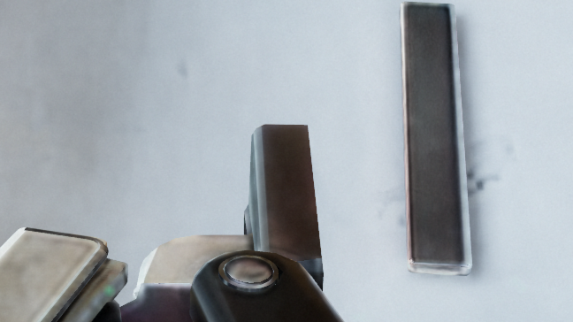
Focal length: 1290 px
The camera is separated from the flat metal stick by 21.6 cm.
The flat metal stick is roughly 1.1 cm across.
